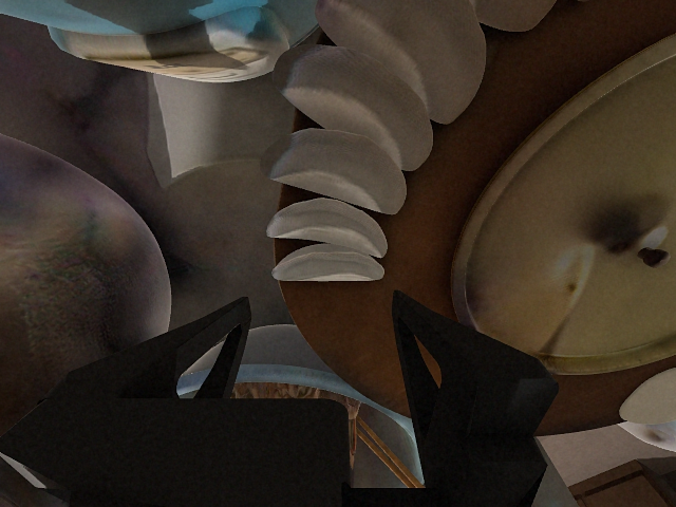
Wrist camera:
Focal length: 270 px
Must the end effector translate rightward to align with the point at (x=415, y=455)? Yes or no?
Yes.
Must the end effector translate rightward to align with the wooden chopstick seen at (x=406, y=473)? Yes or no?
Yes.
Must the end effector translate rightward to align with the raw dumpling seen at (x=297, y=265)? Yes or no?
No.
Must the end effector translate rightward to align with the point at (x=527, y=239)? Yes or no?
Yes.
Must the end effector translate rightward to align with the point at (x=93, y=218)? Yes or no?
No.
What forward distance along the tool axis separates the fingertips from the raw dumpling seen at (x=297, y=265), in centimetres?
~1.5 centimetres.
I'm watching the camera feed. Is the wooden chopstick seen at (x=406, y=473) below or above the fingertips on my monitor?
Below.
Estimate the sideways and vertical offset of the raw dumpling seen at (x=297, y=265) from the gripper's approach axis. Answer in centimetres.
1.4 centimetres to the left, 1.4 centimetres up.
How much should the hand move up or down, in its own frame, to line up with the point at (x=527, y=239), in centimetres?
2.5 centimetres up.
